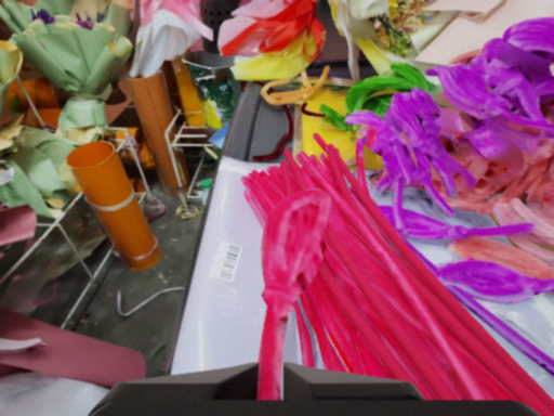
Operator: Okay, how far behind the bouquet at [267, 44] does the orange tube vase at [104, 191] sit? Roughly is fine.
Robot: That's about 11 centimetres.
Operator: As seen in the photo, which lies farther from the camera: the loose purple petal at [485, 273] or the pink pipe cleaner petal at [289, 237]?
Robot: I'd go with the loose purple petal.
Operator: In this picture, how far from the camera is the spot at pixel [194, 352]? Roughly is fine.
Robot: Maybe 22 centimetres.
Operator: For this image, determine the depth of the spot at pixel [505, 33]. Roughly is fine.
Robot: Depth: 29 centimetres.
Operator: How far from the orange tube vase at [104, 191] is the bouquet at [267, 44]? Roughly is fine.
Robot: Roughly 47 centimetres.
Operator: Distance from camera to the spot at pixel [254, 237]: does it exceed 10 centimetres?
Robot: yes
Operator: What is the distance between the camera and the spot at pixel [353, 316]? Roughly is fine.
Robot: Maybe 20 centimetres.
Operator: What distance separates the loose purple petal at [485, 273] from the spot at pixel [62, 157]? Roughly is fine.
Robot: Around 84 centimetres, point to point.
